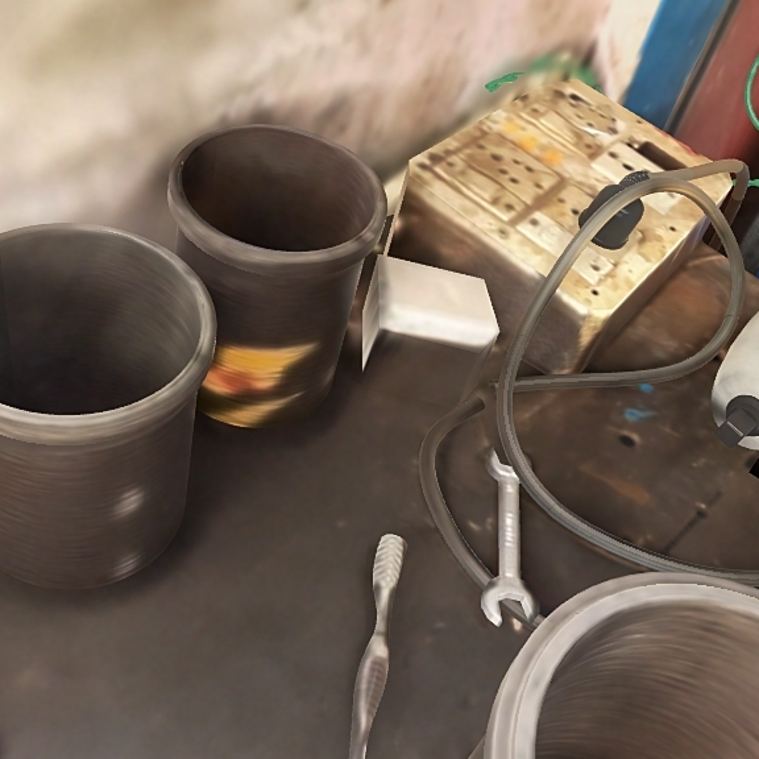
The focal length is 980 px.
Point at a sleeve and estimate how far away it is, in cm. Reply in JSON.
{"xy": [77, 500], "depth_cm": 37.7}
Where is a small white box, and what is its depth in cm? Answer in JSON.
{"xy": [434, 320], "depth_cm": 51.4}
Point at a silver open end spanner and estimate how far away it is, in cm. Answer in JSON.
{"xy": [511, 572], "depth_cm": 46.1}
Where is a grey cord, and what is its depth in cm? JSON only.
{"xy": [527, 477], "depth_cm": 49.9}
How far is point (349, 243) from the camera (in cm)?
42.7
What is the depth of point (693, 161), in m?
0.641
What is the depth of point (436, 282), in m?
0.535
